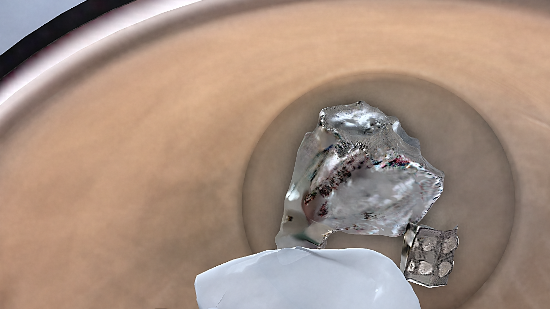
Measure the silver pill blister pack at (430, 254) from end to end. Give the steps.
Physical span ≈ 3.5 cm
Edges: (401, 252), (453, 257)
Apparent span = √((453 − 401)² + (257 − 252)²) = 52 px
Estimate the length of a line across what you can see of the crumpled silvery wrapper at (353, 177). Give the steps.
Physical span ≈ 8.9 cm
Edges: (341, 105), (364, 235)
Apparent span = √((364 − 341)² + (235 − 105)²) = 132 px
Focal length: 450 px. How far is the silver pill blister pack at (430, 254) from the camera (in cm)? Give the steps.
Distance = focal length × physical span ÷ apparent span = 450 × 3.5 ÷ 52 = 30.3 cm
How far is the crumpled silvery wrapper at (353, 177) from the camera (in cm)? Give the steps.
Distance = focal length × physical span ÷ apparent span = 450 × 8.9 ÷ 132 = 30.3 cm
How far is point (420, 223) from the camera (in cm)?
32.7
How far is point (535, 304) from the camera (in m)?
0.27
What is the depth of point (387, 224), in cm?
30.5
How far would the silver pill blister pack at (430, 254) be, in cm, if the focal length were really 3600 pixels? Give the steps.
Distance = focal length × physical span ÷ apparent span = 3600 × 3.5 ÷ 52 = 242.3 cm
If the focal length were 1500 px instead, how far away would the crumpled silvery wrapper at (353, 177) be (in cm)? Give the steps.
Distance = focal length × physical span ÷ apparent span = 1500 × 8.9 ÷ 132 = 101.1 cm
